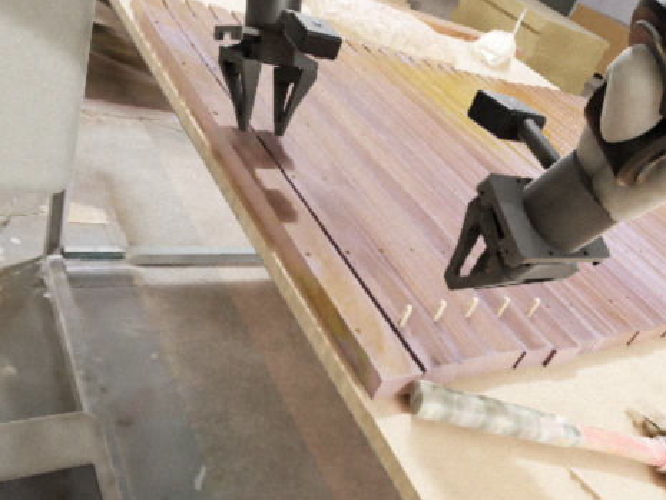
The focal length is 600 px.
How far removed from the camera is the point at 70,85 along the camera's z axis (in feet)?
1.517

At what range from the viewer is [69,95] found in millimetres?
466

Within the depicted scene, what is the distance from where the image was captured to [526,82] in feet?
5.381

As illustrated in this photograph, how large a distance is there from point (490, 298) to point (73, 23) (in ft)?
1.354

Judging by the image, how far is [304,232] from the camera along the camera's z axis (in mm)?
554

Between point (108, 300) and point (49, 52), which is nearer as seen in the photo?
point (49, 52)

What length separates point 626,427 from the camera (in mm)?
520

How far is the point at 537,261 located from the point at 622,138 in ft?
0.335

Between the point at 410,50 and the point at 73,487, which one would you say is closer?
the point at 73,487

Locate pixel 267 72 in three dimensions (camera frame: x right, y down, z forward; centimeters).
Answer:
(-9.0, -24.8, 86.6)

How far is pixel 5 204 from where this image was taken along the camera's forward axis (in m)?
1.847

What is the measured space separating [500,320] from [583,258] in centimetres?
15.8

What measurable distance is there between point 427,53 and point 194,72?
757mm

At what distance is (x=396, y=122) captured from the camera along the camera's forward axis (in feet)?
2.941

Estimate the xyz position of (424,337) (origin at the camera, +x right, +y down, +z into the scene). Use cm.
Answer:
(7.6, 7.2, 48.7)

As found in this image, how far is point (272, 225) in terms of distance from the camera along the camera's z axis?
56.8 cm

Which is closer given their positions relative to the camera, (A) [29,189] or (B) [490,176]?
(B) [490,176]
